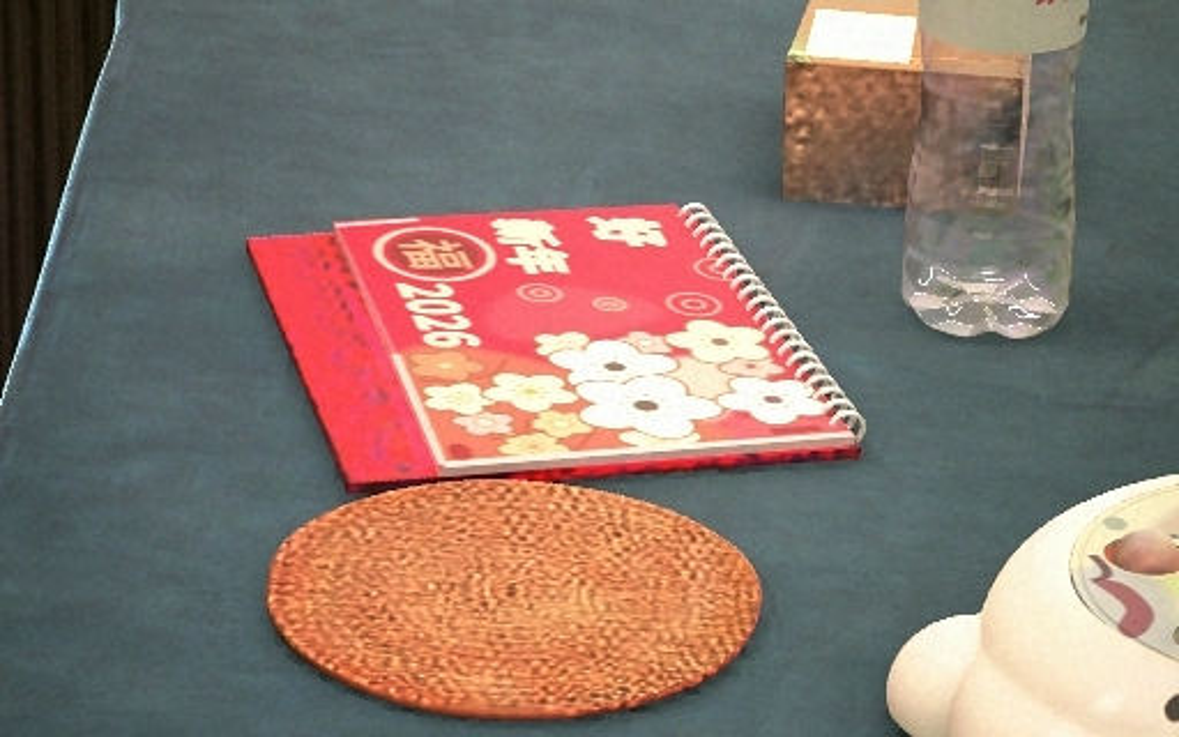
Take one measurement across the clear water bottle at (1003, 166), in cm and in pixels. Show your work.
Actual span ~ 5.9 cm
Edge pixels: (912, 161), (1074, 171)
Span in pixels = sqrt((1074 - 912)**2 + (171 - 161)**2) = 162 px
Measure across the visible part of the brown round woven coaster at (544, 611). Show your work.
Actual span ~ 15.6 cm
Edge pixels: (265, 599), (762, 599)
Span in pixels = 762 - 265 = 497 px
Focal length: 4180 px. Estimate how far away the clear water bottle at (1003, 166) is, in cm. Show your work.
Depth = focal length * actual span / span in pixels = 4180 * 5.9 / 162 = 152.2 cm
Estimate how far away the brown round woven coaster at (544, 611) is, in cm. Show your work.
Depth = focal length * actual span / span in pixels = 4180 * 15.6 / 497 = 131.2 cm
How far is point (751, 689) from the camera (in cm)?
127.1
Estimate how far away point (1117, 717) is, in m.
1.179
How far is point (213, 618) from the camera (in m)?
1.300
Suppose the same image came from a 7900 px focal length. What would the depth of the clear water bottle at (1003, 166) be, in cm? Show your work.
Depth = focal length * actual span / span in pixels = 7900 * 5.9 / 162 = 287.7 cm
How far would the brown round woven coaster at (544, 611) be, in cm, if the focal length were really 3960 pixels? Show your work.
Depth = focal length * actual span / span in pixels = 3960 * 15.6 / 497 = 124.3 cm
